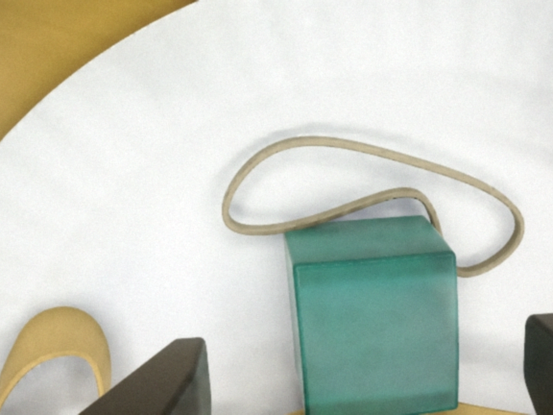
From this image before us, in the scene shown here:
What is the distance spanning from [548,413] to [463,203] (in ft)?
0.256

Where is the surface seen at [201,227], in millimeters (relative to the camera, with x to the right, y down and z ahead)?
(-16, 4, 174)

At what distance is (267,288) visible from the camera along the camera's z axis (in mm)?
179

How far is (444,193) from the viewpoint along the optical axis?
17.5 cm

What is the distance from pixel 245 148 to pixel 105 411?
89 mm

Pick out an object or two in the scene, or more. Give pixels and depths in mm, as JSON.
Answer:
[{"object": "small green block", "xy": [379, 320], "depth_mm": 155}, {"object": "thin rubber band", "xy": [471, 271], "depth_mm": 176}]

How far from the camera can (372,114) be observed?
0.166m

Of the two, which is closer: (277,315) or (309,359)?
(309,359)

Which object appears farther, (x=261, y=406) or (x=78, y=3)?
(x=261, y=406)

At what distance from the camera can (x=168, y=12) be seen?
0.162 m

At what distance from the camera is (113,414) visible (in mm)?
83

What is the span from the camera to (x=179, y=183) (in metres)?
0.167

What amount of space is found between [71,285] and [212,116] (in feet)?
0.156

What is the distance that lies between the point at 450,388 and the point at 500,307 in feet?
0.104

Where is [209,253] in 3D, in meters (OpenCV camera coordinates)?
(-0.014, 0.010, 0.176)

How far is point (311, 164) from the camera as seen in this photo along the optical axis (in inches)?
6.75

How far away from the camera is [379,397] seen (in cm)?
16.0

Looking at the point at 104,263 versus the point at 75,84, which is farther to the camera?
the point at 104,263
